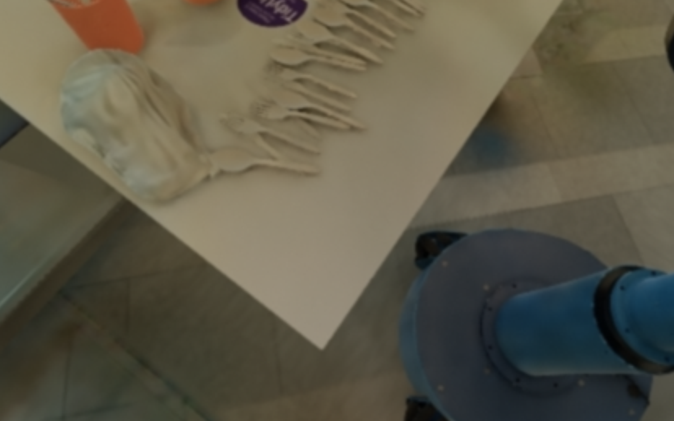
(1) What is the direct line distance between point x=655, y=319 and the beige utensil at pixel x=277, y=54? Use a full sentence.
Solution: Point x=655, y=319 and the beige utensil at pixel x=277, y=54 sit about 65.6 cm from each other.
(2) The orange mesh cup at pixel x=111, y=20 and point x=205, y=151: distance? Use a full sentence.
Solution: The direct distance between the orange mesh cup at pixel x=111, y=20 and point x=205, y=151 works out to 21.8 cm.
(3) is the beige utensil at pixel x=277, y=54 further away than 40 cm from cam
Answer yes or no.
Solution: Yes
